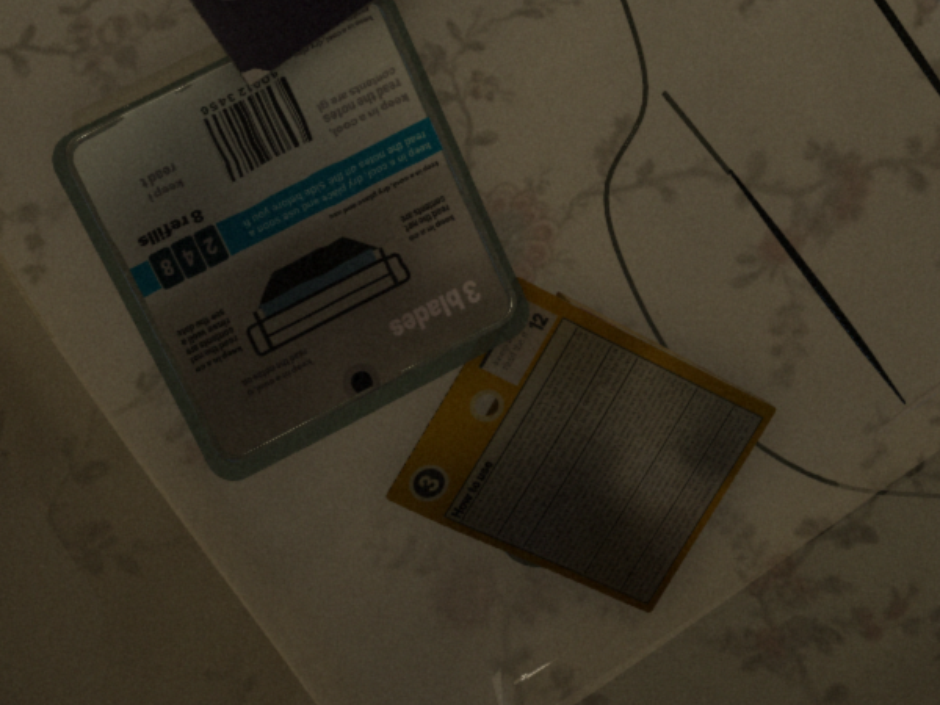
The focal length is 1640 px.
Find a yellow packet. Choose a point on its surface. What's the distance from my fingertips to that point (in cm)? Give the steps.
Where the fingertips would meet: pixel (360, 334), depth ≈ 9.7 cm
Yellow packet: pixel (621, 498), depth ≈ 51.5 cm
Forward = object depth − fingertip depth = 51.5 − 9.7 = 41.8 cm
Right of the fingertips ≈ 8.4 cm
Down from the fingertips ≈ 10.3 cm
Straight-line distance = √(forward² + right² + down²) = √(41.8² + 8.4² + 10.3²) = 43.9 cm
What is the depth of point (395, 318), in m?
0.47
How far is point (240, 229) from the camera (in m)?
0.45
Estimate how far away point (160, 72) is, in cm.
47.0
